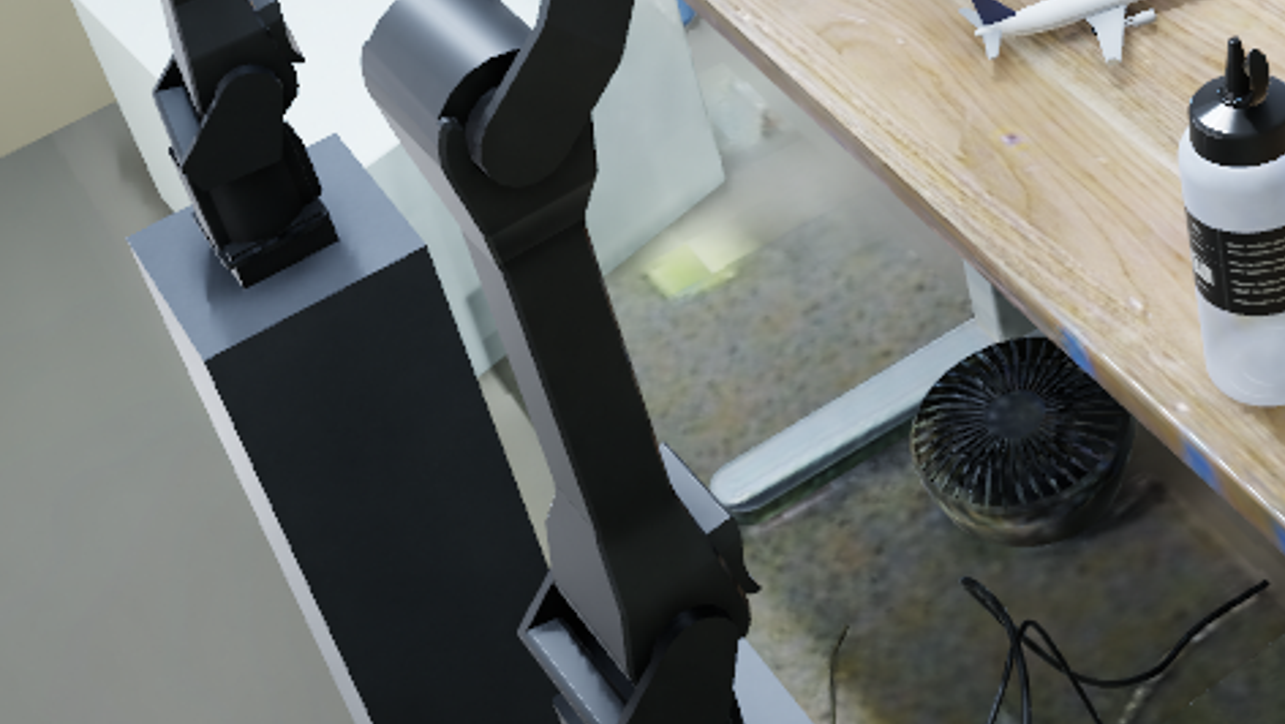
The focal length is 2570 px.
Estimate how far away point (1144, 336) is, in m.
1.266
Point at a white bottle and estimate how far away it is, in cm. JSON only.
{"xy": [1272, 295], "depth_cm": 116.2}
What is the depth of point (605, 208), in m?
2.722
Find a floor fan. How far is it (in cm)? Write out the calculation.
Pixel: (997, 412)
Edge pixels: (945, 370), (1096, 522)
Size in the image = √((1096 − 945)² + (522 − 370)²) = 214 px
Real size ≈ 20.4 cm
Distance = focal length × real size ÷ size in the image = 2570 × 20.4 ÷ 214 = 245.0 cm
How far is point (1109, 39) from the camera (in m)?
1.435
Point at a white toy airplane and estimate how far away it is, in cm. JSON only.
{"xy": [1109, 4], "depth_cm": 145.8}
